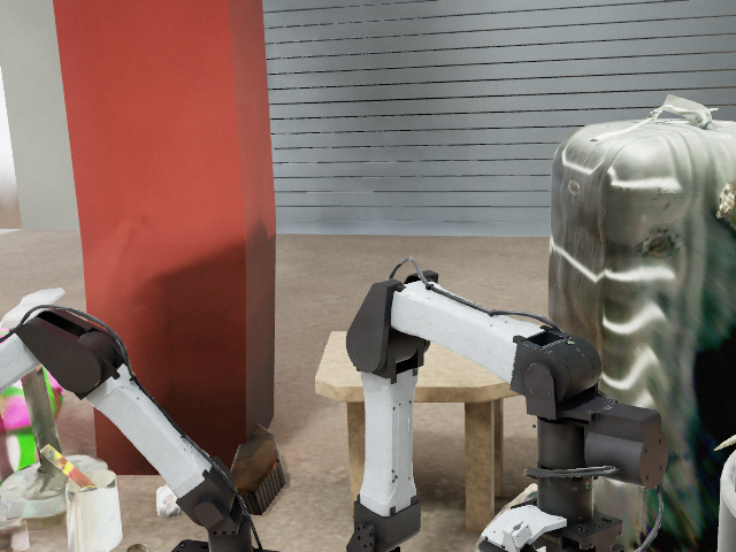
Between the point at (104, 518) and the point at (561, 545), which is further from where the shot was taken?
The point at (104, 518)
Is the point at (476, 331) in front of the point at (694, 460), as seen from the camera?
Yes
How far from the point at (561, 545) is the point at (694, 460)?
~33.6 centimetres
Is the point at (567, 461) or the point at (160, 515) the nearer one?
The point at (567, 461)
